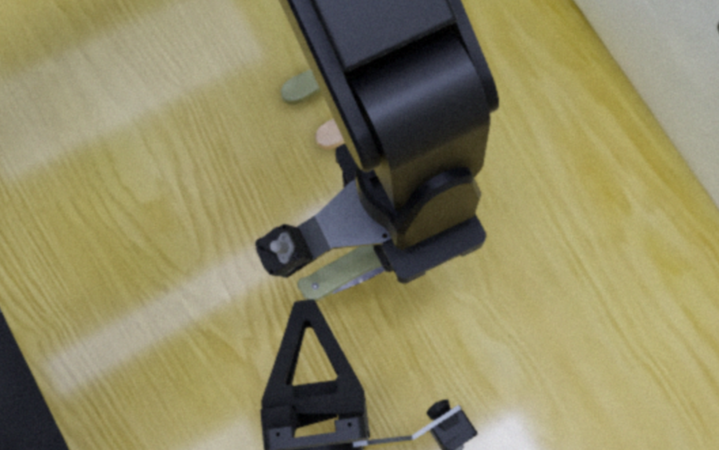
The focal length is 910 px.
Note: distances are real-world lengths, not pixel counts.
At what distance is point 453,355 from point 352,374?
20.1cm

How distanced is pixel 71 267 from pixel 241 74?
0.234m

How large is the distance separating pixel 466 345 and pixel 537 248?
111 millimetres

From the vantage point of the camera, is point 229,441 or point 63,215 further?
point 63,215

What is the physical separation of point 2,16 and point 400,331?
0.478 m

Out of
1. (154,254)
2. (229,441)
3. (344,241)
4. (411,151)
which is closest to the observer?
(411,151)

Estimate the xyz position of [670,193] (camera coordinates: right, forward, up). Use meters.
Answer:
(0.288, 0.827, 0.029)

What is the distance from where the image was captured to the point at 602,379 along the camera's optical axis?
0.774 metres

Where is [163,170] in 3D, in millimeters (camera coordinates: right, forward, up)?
(-176, 836, 49)

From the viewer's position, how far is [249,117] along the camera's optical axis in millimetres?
852

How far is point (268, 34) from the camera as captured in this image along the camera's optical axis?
0.879 meters

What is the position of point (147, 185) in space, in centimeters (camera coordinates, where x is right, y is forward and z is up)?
(-19.0, 83.1, 3.5)

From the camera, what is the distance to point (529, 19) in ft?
2.899

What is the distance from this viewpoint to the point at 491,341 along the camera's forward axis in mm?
785

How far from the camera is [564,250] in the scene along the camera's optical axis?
0.810 meters

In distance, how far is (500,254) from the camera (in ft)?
2.656

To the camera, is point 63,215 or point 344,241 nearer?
point 344,241

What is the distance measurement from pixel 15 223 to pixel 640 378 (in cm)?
56.4

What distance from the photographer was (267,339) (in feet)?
2.582

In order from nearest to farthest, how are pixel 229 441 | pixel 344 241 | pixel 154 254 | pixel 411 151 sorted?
1. pixel 411 151
2. pixel 344 241
3. pixel 229 441
4. pixel 154 254

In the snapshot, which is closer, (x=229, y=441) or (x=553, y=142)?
(x=229, y=441)

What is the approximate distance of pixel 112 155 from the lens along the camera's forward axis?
0.841m

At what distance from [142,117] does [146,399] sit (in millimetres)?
258
